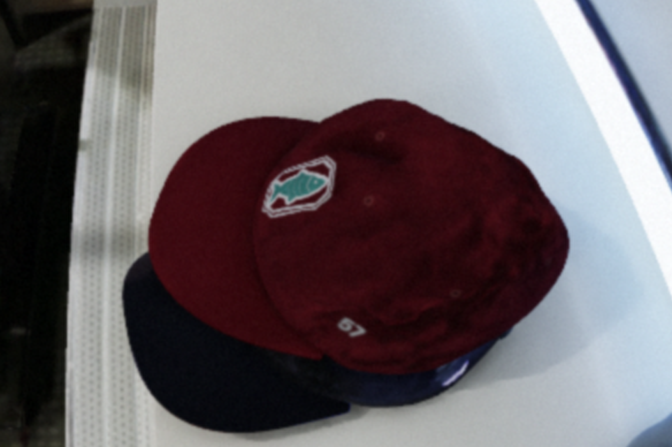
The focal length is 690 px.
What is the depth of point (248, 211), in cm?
46.4
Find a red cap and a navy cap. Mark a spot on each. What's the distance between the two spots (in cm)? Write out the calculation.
Red cap: at (377, 248), depth ~ 41.5 cm
Navy cap: at (202, 371), depth ~ 43.7 cm
Offset in the image plane ~ 13.6 cm
Depth offset = 43.7 - 41.5 = 2.2 cm
Total distance = sqrt(offset in the image plane**2 + depth offset**2) = sqrt(13.6**2 + 2.2**2) = 13.8 cm
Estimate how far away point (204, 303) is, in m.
0.445
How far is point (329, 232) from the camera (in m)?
0.420
